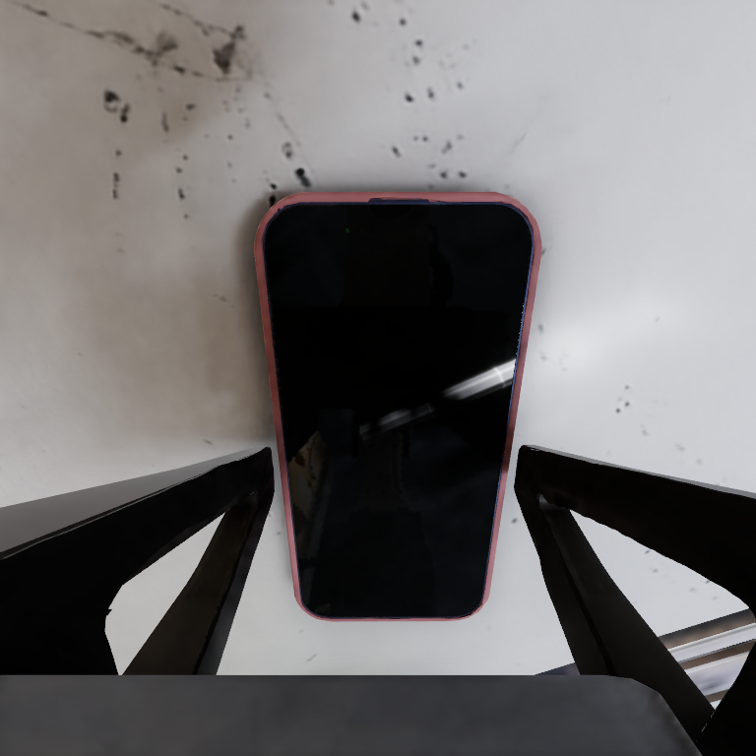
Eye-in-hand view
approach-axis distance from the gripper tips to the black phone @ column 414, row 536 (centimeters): 0.7
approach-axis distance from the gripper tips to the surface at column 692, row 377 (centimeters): 1.8
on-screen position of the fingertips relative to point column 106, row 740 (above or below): above
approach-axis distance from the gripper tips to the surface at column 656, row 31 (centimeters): 1.7
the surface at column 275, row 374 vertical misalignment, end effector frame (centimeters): up by 2.8
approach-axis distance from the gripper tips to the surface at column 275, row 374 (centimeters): 0.5
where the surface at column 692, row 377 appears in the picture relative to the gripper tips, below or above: above
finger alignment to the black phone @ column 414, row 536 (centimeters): right by 0.8, then down by 3.3
